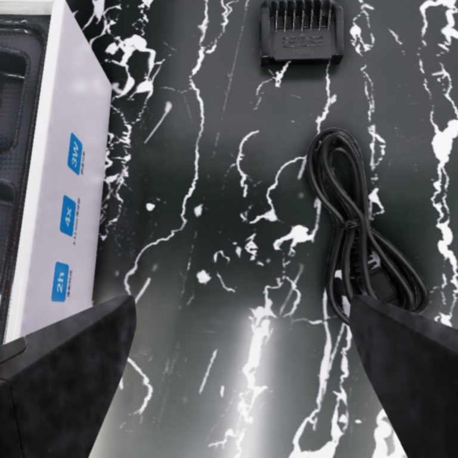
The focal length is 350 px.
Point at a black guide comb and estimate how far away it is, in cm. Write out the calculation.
Pixel: (326, 28)
Edge pixels: (259, 33), (343, 32)
Apparent size = √((343 − 259)² + (33 − 32)²) = 84 px
True size ≈ 4.8 cm
Distance from the camera = focal length × true size / apparent size = 350 × 4.8 / 84 = 20.0 cm
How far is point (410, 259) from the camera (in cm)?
18.7
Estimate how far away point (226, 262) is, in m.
0.19
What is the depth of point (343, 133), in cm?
19.3
